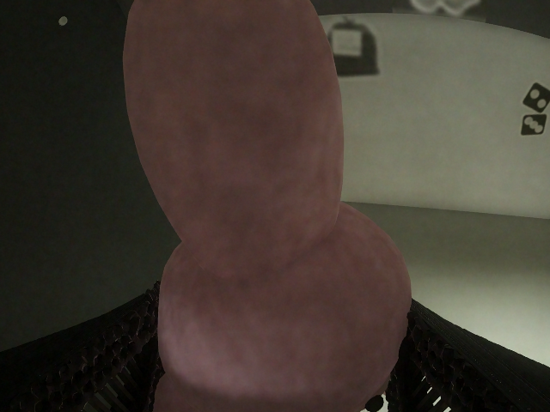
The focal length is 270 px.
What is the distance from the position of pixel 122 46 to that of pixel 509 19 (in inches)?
10.57

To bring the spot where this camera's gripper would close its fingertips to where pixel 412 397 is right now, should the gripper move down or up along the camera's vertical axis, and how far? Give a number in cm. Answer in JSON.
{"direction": "down", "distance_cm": 2.4}

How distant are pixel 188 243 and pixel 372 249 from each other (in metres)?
0.046

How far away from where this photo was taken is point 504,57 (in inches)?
4.47

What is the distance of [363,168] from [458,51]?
0.471 feet

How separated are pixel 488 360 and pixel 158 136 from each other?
0.073m

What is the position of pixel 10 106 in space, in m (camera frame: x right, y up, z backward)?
(-0.150, 0.057, -0.094)

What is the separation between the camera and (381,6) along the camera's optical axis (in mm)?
120

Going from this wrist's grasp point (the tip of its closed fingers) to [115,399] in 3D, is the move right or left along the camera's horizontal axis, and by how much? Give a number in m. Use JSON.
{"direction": "left", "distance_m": 0.046}

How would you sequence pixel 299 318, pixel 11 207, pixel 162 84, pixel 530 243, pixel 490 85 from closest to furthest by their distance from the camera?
pixel 162 84 < pixel 299 318 < pixel 11 207 < pixel 490 85 < pixel 530 243

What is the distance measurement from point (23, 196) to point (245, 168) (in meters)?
0.161

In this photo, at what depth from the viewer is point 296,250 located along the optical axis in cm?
5.7

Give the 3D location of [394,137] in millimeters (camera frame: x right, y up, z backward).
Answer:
(101, 57, -208)

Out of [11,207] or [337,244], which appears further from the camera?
[11,207]

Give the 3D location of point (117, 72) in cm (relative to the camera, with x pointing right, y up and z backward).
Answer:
(-12.0, 10.2, -16.5)

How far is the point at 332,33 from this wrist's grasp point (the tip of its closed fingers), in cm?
16.1

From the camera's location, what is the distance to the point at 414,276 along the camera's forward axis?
23.5 centimetres

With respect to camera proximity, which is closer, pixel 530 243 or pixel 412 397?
pixel 412 397

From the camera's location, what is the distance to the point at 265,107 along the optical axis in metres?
0.035

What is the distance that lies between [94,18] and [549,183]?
42.6 centimetres

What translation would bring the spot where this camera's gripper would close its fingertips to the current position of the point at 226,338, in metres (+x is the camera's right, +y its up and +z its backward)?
(-0.011, 0.006, 0.043)

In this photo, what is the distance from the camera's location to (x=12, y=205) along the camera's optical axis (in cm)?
10.4

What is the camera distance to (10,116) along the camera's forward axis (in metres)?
0.096

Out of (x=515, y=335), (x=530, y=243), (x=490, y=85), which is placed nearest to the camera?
(x=490, y=85)

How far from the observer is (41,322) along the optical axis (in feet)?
0.390

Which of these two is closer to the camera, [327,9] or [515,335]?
[327,9]

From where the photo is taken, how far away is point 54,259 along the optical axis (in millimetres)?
133
